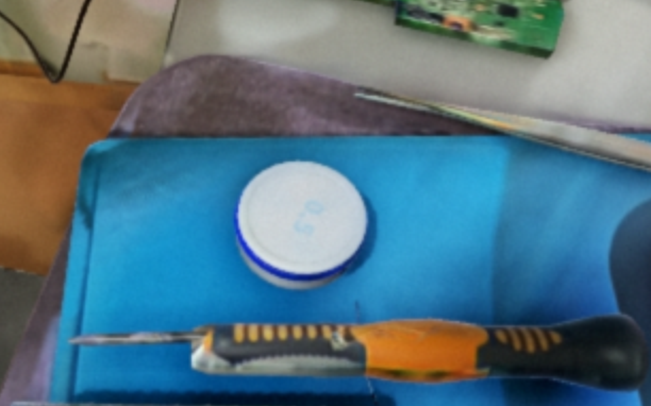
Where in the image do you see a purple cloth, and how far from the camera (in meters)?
(254, 111), 0.182 meters

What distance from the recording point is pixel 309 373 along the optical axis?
0.131 metres

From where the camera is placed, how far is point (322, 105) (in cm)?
18.7

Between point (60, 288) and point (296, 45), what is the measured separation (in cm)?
11.7

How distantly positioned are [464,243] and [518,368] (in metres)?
0.040

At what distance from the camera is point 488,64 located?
0.213 meters

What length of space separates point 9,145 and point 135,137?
1.059 m

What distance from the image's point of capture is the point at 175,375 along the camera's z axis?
134mm

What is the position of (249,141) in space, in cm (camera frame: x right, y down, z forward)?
(-2.5, -1.8, 17.4)

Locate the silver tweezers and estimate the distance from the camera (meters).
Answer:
(586, 145), 0.185 meters

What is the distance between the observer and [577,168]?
0.187m

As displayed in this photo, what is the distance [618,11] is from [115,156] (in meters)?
0.181

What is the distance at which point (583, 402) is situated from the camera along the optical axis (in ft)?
0.493

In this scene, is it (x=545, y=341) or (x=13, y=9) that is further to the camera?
(x=13, y=9)

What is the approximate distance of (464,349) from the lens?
0.135m

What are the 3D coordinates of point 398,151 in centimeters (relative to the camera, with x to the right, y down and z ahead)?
(1.9, -1.4, 18.0)

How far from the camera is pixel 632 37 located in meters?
0.228
